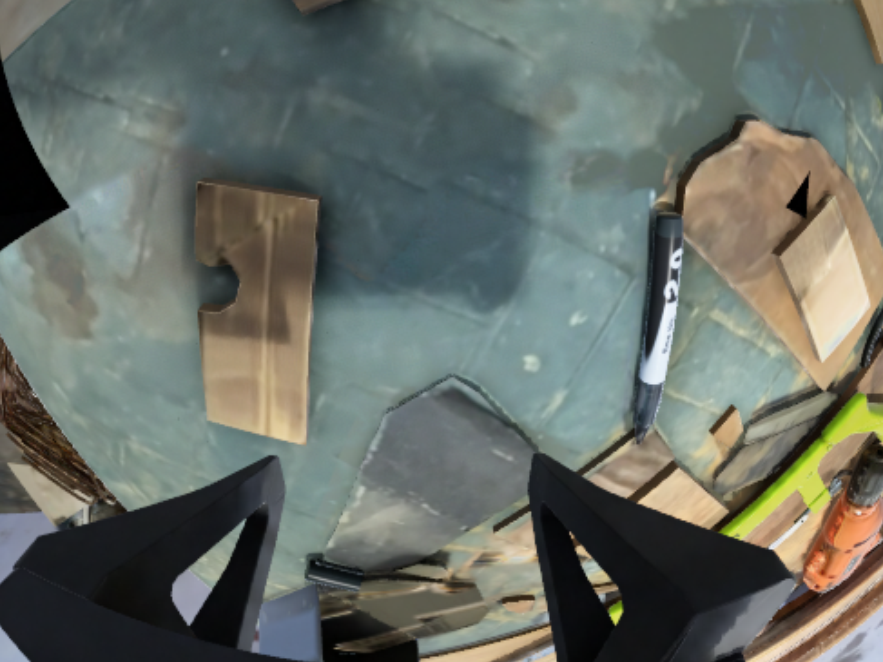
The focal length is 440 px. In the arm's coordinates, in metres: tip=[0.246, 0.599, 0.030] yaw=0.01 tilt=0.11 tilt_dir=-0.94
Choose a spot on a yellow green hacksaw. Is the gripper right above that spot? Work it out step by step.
Yellow green hacksaw: at (882, 419)
Spot straight below the gripper: (400, 360)
Error right in the picture: about 0.341 m
Error up in the picture: about -0.069 m
Picture right, in the arm's axes = (cos(yaw), sin(yaw)) = (cos(0.01), sin(0.01)) = (1.000, 0.010)
Picture up, in the arm's axes = (-sin(yaw), cos(yaw)) = (-0.010, 1.000)
Move = error right * picture right + error up * picture up = 0.341 * (1.000, 0.010) + (-0.069) * (-0.010, 1.000) = (0.342, -0.066) m
Target = tip + move = (0.246, 0.599) + (0.342, -0.066) = (0.588, 0.533) m
Distance to move = sqrt(0.342^2 + (-0.066)^2) = 0.348 m
Lined up (within 0.02 m)? 0.348 >= 0.02, so no
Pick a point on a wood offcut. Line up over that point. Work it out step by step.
Wood offcut: at (834, 309)
Spot straight below the gripper: (400, 360)
Error right in the picture: about 0.234 m
Error up in the picture: about 0.018 m
Picture right, in the arm's axes = (cos(yaw), sin(yaw)) = (cos(0.01), sin(0.01)) = (1.000, 0.010)
Picture up, in the arm's axes = (-sin(yaw), cos(yaw)) = (-0.010, 1.000)
Move = error right * picture right + error up * picture up = 0.234 * (1.000, 0.010) + 0.018 * (-0.010, 1.000) = (0.234, 0.020) m
Target = tip + move = (0.246, 0.599) + (0.234, 0.020) = (0.480, 0.619) m
Distance to move = sqrt(0.234^2 + 0.020^2) = 0.235 m
Lined up before the move (within 0.02 m)? 0.235 >= 0.02, so no
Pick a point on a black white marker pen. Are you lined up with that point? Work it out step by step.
Black white marker pen: at (657, 314)
Spot straight below the gripper: (400, 360)
Error right in the picture: about 0.104 m
Error up in the picture: about 0.021 m
Picture right, in the arm's axes = (cos(yaw), sin(yaw)) = (cos(0.01), sin(0.01)) = (1.000, 0.010)
Picture up, in the arm's axes = (-sin(yaw), cos(yaw)) = (-0.010, 1.000)
Move = error right * picture right + error up * picture up = 0.104 * (1.000, 0.010) + 0.021 * (-0.010, 1.000) = (0.104, 0.022) m
Target = tip + move = (0.246, 0.599) + (0.104, 0.022) = (0.350, 0.621) m
Distance to move = sqrt(0.104^2 + 0.022^2) = 0.106 m
Lined up (within 0.02 m)? 0.106 >= 0.02, so no
